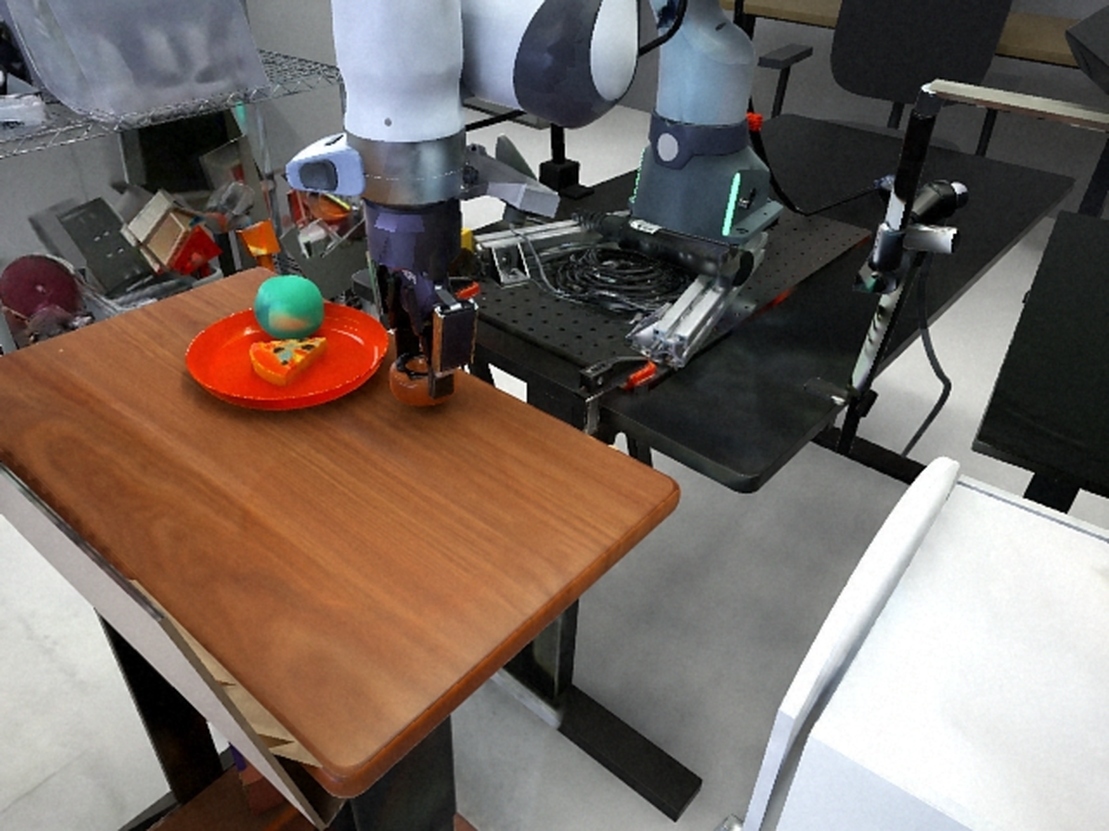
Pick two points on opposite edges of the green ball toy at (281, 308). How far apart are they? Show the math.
Real size ≈ 6.4 cm
Edge pixels: (255, 308), (324, 308)
Size in pixels = 324 - 255 = 69 px
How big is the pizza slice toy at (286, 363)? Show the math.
Real size ≈ 5.5 cm
Edge pixels: (253, 367), (315, 360)
Size in pixels = √((315 - 253)² + (367 - 360)²) = 62 px
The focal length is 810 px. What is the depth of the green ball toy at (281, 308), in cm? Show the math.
Depth = focal length · real size / size in pixels = 810 · 6.4 / 69 = 75.1 cm
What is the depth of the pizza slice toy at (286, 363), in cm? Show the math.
Depth = focal length · real size / size in pixels = 810 · 5.5 / 62 = 71.9 cm
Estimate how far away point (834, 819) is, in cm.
39.7
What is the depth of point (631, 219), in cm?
102.0
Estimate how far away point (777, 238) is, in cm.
118.5
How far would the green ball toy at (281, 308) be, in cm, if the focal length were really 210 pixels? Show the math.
Depth = focal length · real size / size in pixels = 210 · 6.4 / 69 = 19.5 cm
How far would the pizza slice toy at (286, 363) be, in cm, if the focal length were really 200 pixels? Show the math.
Depth = focal length · real size / size in pixels = 200 · 5.5 / 62 = 17.7 cm
